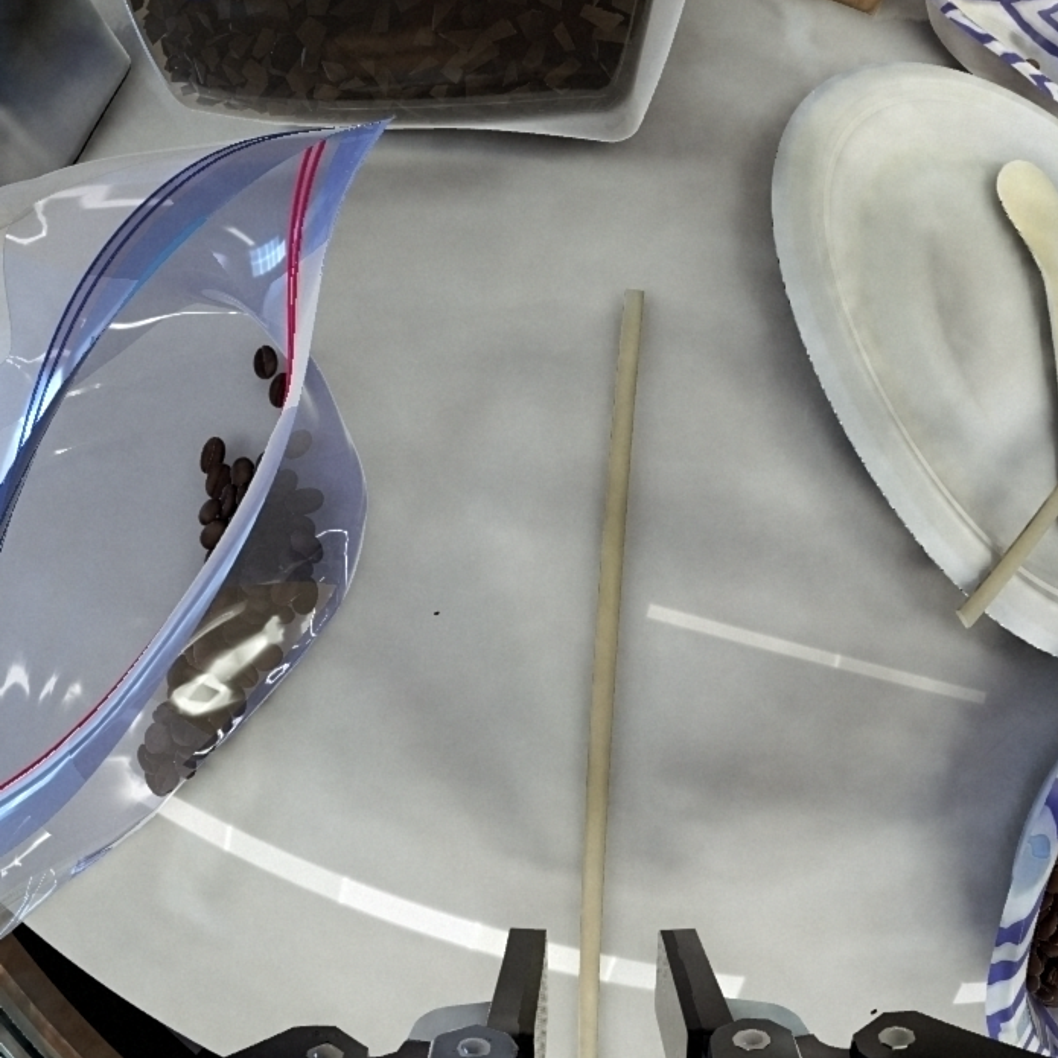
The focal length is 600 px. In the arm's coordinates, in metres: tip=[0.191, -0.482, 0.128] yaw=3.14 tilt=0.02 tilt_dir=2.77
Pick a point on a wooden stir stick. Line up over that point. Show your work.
Wooden stir stick: at (591, 975)
Where the gripper would land: (598, 909)
Gap right in the image ≈ -0.002 m
Gap up in the image ≈ -0.020 m
Image right, in the arm's axes = (cos(yaw), sin(yaw)) = (cos(3.14), sin(3.14)) = (-1.000, 0.002)
Image up, in the arm's axes = (-sin(yaw), cos(yaw)) = (-0.002, -1.000)
Move = gap right × image right + gap up × image up = -0.002 × (-1.000, 0.002) + (-0.020) × (-0.002, -1.000) = (0.002, 0.020) m
Target = tip + move = (0.191, -0.482) + (0.002, 0.020) = (0.193, -0.462) m
Length of the move = √(0.002² + 0.020²) = 0.02010 m
Already lined up (within 0.02 m)? 0.02010 ≥ 0.02, so no
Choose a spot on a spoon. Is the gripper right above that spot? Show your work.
Spoon: at (1022, 186)
Where the gripper would land: (598, 909)
Gap right in the image ≈ 0.166 m
Gap up in the image ≈ 0.231 m
Image right, in the arm's axes = (cos(yaw), sin(yaw)) = (cos(3.14), sin(3.14)) = (-1.000, 0.002)
Image up, in the arm's axes = (-sin(yaw), cos(yaw)) = (-0.002, -1.000)
Move = gap right × image right + gap up × image up = 0.166 × (-1.000, 0.002) + 0.231 × (-0.002, -1.000) = (-0.166, -0.231) m
Target = tip + move = (0.191, -0.482) + (-0.166, -0.231) = (0.025, -0.713) m
Length of the move = √((-0.166)² + (-0.231)²) = 0.284 m
Lined up (within 0.02 m)? 0.284 ≥ 0.02, so no
